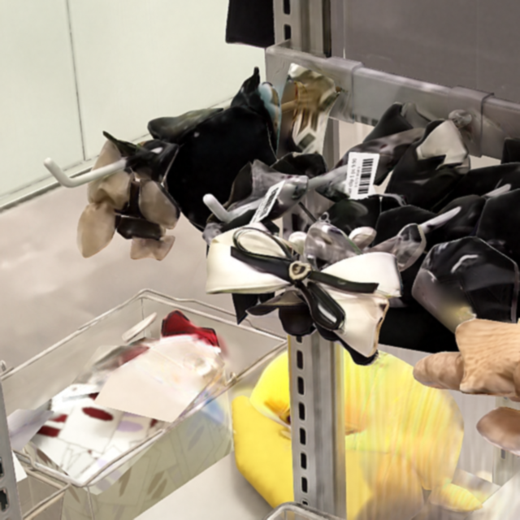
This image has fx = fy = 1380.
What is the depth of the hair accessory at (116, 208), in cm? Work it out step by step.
True span ≈ 5.7 cm
Edges: (78, 222), (168, 191)
Span in pixels = √((168 - 78)² + (222 - 191)²) = 95 px
Depth = focal length · true span / span in pixels = 1380 · 5.7 / 95 = 82.8 cm
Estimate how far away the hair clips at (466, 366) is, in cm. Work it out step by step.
True span ≈ 3.3 cm
Edges: (466, 321), (466, 394)
Span in pixels = 394 - 321 = 73 px
Depth = focal length · true span / span in pixels = 1380 · 3.3 / 73 = 62.4 cm
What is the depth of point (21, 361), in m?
1.955
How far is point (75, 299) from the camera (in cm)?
211.5
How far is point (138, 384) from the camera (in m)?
1.549
